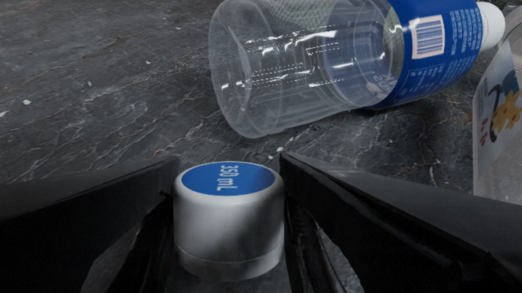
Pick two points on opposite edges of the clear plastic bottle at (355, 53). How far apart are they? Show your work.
Physical span ≈ 12.7 cm
Endpoints: (210, 72), (482, 38)
Span in pixels = sqrt((482 - 210)^2 + (72 - 38)^2) = 274 px
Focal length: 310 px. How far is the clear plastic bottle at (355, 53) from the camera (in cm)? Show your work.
Distance = focal length * physical span / span in pixels = 310 * 12.7 / 274 = 14.4 cm
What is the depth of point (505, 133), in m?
0.111
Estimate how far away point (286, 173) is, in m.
0.078
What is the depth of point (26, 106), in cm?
17.0
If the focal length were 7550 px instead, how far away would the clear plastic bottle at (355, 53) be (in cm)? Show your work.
Distance = focal length * physical span / span in pixels = 7550 * 12.7 / 274 = 349.9 cm
